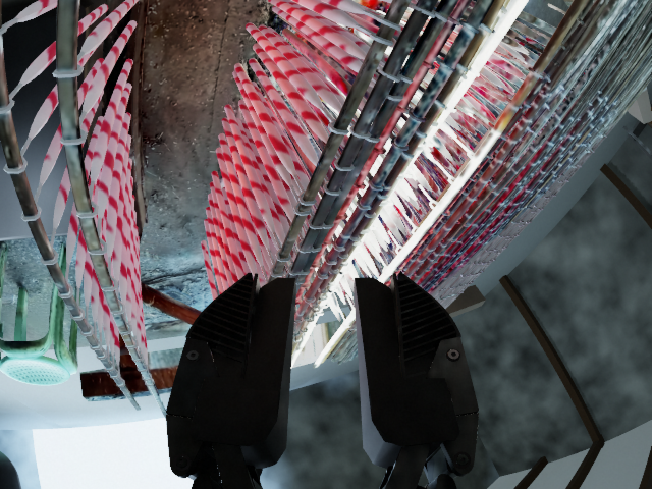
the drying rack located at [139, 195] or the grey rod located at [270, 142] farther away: the drying rack
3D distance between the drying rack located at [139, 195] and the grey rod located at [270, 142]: 0.69 m
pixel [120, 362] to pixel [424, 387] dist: 0.61 m
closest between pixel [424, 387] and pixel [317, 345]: pixel [424, 387]
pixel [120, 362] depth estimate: 0.50 m
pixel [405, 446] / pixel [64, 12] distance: 0.22 m
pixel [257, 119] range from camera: 0.35 m
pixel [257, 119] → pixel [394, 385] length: 0.34 m
